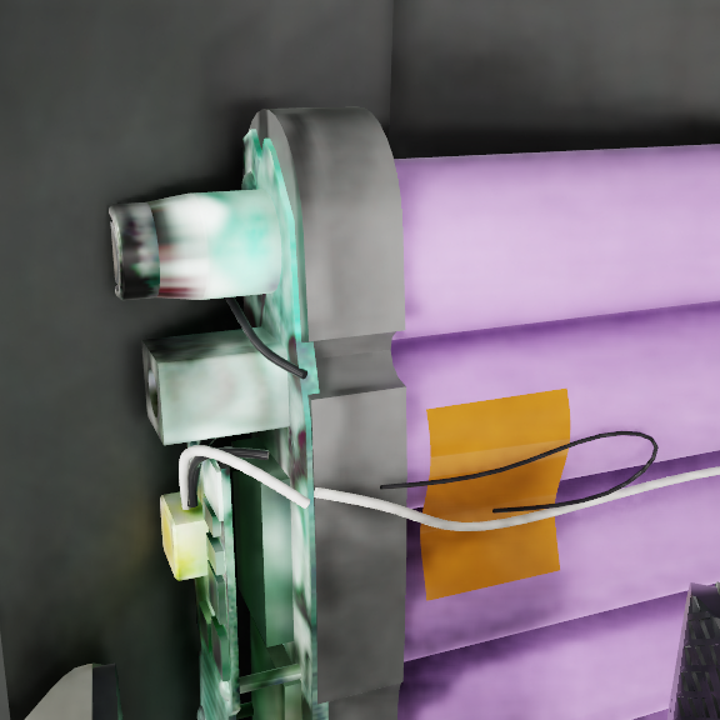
**Sideways, where's the spot at pixel (194, 248) compared to the fingertips? In inches, please. Format: JSON Use signs: + is right.**
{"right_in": -0.8}

**Which way is the spot at pixel (564, 84), left or right of the gripper jaws? Format: JSON**
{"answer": "right"}

**How far past the fingertips, in the pointing direction, is the spot at pixel (564, 84)? In inches, please. Format: JSON**
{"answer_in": 2.7}

